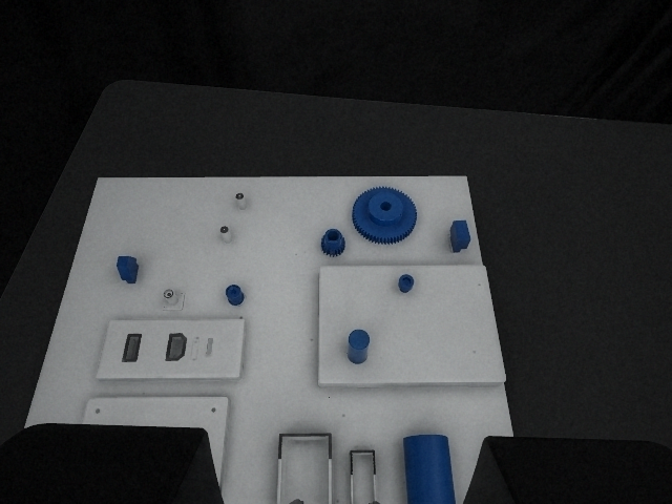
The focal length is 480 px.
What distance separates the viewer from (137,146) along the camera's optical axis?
1.727 ft

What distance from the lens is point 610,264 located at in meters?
0.46

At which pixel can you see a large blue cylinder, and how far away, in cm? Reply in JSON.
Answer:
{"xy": [422, 457], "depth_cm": 33.6}

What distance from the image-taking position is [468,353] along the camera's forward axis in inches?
15.42

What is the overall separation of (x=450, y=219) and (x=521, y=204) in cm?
8.2

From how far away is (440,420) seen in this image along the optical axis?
14.92 inches

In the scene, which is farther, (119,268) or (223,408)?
(119,268)

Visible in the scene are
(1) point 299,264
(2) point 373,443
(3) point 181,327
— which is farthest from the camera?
(1) point 299,264

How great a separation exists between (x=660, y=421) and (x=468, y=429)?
159 mm

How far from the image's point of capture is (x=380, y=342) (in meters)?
0.40

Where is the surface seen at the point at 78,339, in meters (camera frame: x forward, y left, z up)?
(0.410, 0.222, -0.075)

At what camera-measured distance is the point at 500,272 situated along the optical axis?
45.3 centimetres

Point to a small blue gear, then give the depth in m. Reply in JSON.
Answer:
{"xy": [336, 240], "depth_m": 0.436}

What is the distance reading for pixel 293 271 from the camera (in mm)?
443

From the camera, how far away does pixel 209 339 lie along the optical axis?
403 millimetres

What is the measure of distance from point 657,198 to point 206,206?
0.47m

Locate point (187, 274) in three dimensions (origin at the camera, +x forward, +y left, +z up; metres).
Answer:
(0.441, 0.137, -0.021)

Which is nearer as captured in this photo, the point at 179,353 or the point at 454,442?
the point at 454,442

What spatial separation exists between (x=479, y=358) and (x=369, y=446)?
0.11 meters
